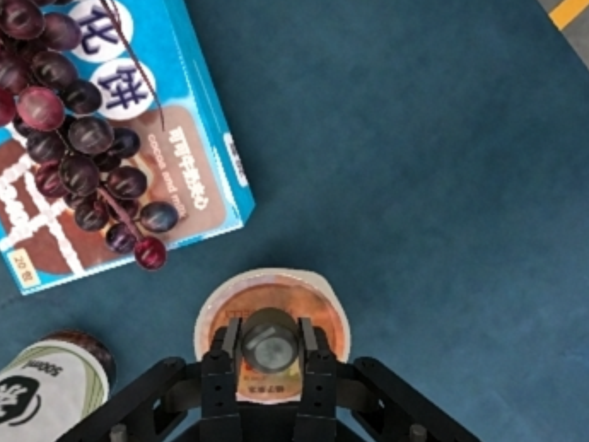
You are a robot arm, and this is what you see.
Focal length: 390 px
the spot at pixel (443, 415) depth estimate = 130 millimeters
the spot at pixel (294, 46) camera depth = 246 millimeters
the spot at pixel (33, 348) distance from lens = 242 millimeters
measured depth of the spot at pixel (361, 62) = 250 millimeters
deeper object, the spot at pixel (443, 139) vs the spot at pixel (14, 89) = The spot at pixel (443, 139)
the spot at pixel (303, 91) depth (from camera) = 251 millimeters
